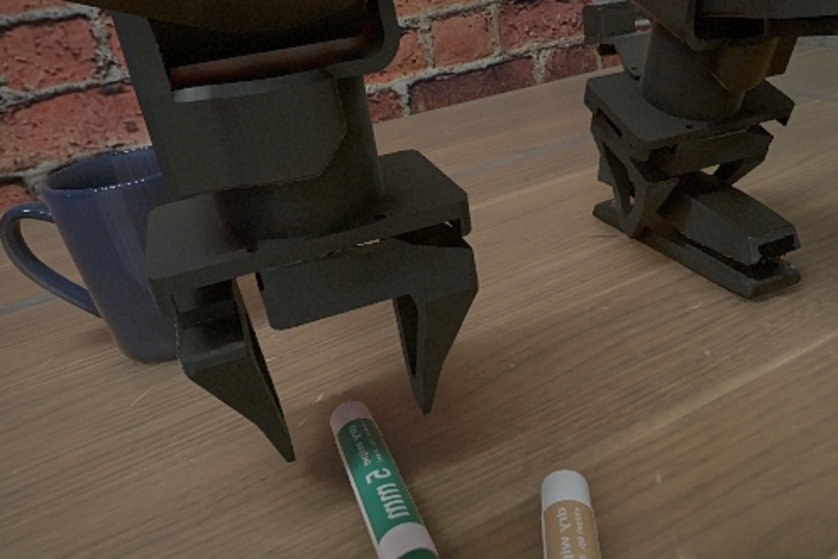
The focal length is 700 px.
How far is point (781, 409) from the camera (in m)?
0.29
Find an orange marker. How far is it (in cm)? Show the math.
Position in the image: (561, 502)
Opposite edges: (541, 517), (594, 513)
Apparent size = √((594 − 541)² + (517 − 513)²) = 53 px
Actual size ≈ 1.7 cm
Distance = focal length × actual size / apparent size = 700 × 1.7 / 53 = 22.5 cm
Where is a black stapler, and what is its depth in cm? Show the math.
Position in the image: (713, 236)
Opposite edges: (706, 279), (752, 196)
Apparent size = √((752 − 706)² + (279 − 196)²) = 95 px
Actual size ≈ 5.2 cm
Distance = focal length × actual size / apparent size = 700 × 5.2 / 95 = 38.3 cm
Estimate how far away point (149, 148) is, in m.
0.40
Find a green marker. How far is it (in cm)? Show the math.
Position in the image: (383, 519)
Opposite edges: (355, 497), (400, 476)
Apparent size = √((400 − 355)² + (497 − 476)²) = 50 px
Actual size ≈ 1.8 cm
Distance = focal length × actual size / apparent size = 700 × 1.8 / 50 = 25.2 cm
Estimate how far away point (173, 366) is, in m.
0.38
